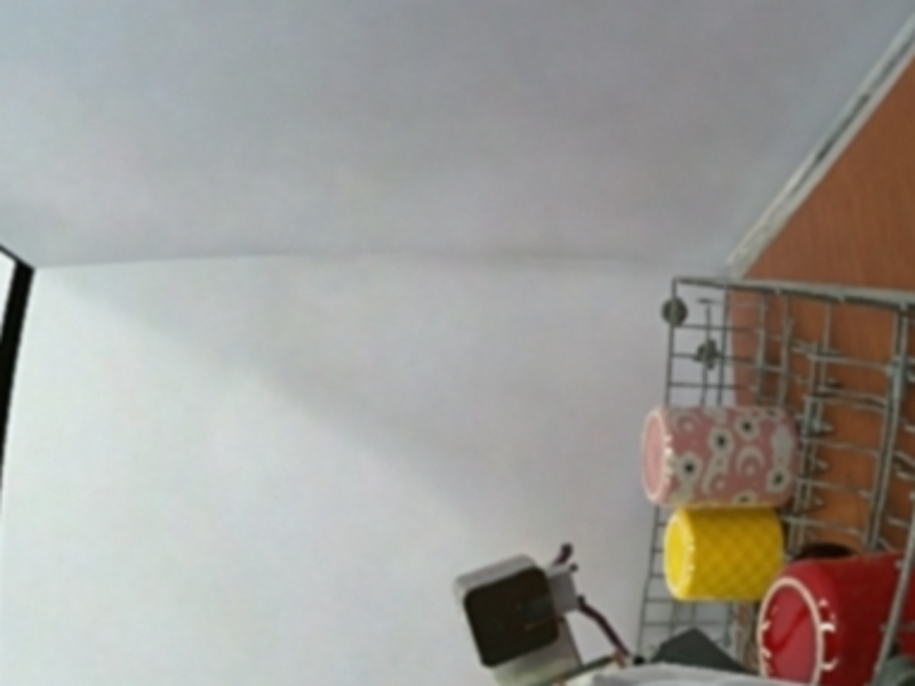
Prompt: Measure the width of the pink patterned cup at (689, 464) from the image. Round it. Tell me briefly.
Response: Best guess: 8cm.

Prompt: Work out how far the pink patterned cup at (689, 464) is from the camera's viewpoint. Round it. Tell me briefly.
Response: About 53cm.

